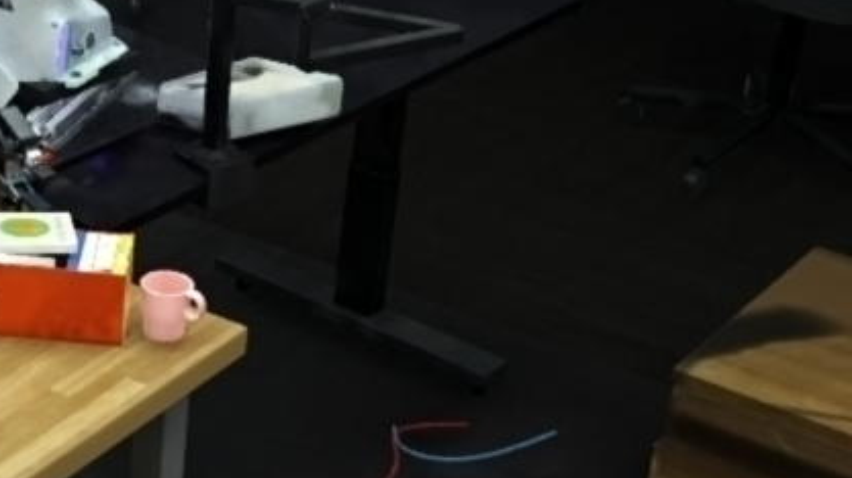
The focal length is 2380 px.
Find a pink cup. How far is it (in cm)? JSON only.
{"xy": [156, 289], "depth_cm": 279.4}
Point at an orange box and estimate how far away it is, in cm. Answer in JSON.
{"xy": [72, 295], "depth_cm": 273.0}
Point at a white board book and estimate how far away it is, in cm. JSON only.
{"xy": [19, 240], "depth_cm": 273.7}
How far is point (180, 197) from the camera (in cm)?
313.3
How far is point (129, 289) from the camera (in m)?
2.813
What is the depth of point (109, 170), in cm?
317.7
